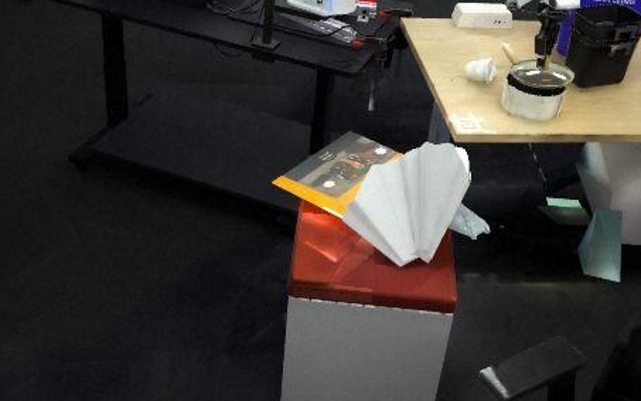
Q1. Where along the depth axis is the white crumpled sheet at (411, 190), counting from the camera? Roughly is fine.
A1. 2.0 meters.

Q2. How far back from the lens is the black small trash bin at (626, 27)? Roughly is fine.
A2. 2.4 meters.

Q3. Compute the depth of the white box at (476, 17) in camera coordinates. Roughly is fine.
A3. 2.8 meters.

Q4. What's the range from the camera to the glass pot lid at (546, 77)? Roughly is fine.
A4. 2.3 meters.

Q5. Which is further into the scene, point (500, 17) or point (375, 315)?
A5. Point (500, 17).

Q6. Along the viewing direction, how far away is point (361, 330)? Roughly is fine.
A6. 2.1 meters.

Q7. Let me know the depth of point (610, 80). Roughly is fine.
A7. 2.5 meters.

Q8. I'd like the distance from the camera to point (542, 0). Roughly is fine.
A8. 2.2 meters.

